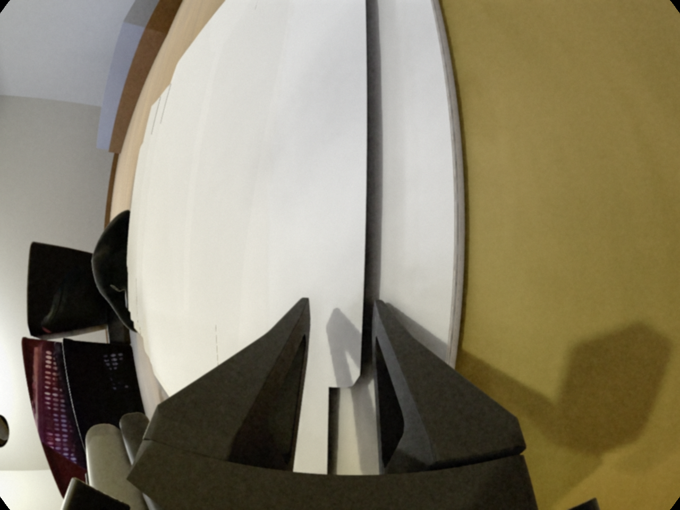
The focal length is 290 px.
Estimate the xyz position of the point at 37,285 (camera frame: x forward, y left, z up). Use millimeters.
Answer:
(582, 1022, -102)

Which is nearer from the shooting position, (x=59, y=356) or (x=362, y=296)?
(x=362, y=296)

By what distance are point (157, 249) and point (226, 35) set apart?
1.081 ft

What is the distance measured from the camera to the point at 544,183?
0.273 feet

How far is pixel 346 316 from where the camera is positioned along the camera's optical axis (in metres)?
0.117

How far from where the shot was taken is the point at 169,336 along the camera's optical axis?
1.121 feet

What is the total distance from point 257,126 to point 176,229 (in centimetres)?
20.0

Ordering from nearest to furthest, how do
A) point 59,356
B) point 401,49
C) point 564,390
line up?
1. point 564,390
2. point 401,49
3. point 59,356

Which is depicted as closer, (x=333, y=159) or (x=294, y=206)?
(x=333, y=159)

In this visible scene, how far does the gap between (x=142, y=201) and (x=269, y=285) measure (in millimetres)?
527

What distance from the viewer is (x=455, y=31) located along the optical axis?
0.102 m

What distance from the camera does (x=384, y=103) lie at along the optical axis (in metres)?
0.116

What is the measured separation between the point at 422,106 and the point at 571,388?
0.405 feet

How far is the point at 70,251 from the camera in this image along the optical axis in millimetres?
716

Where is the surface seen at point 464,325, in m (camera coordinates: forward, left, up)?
(0.103, -0.049, -0.028)

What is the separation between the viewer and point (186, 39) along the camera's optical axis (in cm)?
56.6

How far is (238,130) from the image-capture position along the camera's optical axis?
0.210 meters
